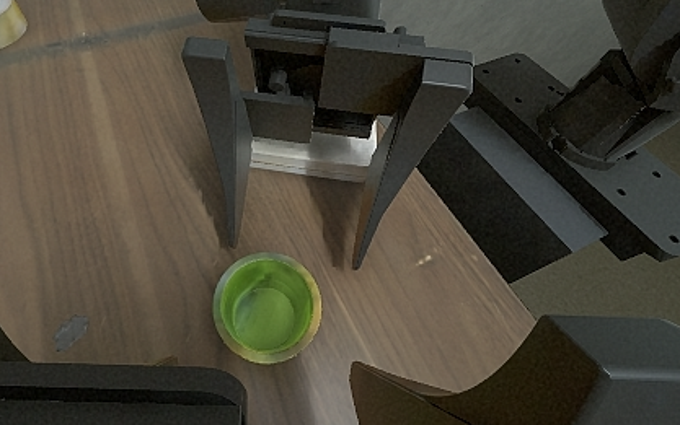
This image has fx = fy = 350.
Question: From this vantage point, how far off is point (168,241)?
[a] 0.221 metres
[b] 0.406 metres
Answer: [a] 0.221 metres

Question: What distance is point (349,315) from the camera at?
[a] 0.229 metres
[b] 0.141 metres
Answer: [a] 0.229 metres

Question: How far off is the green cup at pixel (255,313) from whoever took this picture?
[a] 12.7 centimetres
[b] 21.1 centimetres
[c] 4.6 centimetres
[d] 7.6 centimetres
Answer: [b] 21.1 centimetres

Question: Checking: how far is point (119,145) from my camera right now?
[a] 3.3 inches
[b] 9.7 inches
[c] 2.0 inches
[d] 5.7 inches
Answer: [b] 9.7 inches

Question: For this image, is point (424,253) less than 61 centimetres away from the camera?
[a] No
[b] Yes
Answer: [b] Yes

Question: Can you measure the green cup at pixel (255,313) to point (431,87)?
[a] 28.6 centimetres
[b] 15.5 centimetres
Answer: [b] 15.5 centimetres

